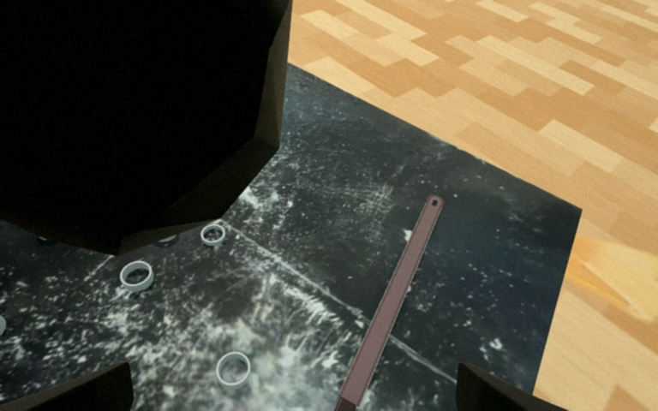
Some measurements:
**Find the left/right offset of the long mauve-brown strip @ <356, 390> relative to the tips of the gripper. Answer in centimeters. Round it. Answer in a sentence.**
For the fingers to line up with the long mauve-brown strip @ <356, 390>, the hand should shift 3 centimeters right.

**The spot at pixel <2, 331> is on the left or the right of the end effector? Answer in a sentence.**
The spot at pixel <2, 331> lies to the gripper's left.

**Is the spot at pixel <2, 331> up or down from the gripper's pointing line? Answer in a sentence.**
For pointing at the spot at pixel <2, 331>, the required vertical shift in the gripper's own frame is down.

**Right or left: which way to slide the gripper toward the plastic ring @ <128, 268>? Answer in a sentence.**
To reach the plastic ring @ <128, 268>, the hand has to go left.

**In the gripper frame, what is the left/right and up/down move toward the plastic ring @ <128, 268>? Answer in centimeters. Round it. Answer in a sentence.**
To center the plastic ring @ <128, 268> on the tool axis, the gripper moves 13 centimeters left and 3 centimeters down.

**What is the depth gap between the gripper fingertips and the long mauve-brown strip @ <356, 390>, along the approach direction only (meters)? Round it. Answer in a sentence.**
In the pointing direction, the distance still to close between the jaws and the long mauve-brown strip @ <356, 390> is 0.11 meters.

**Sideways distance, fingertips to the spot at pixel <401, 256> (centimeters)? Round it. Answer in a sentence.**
Centering the tool tip on the spot at pixel <401, 256> calls for a sideways translation of 7 centimeters right.

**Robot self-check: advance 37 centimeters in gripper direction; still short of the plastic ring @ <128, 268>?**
No.

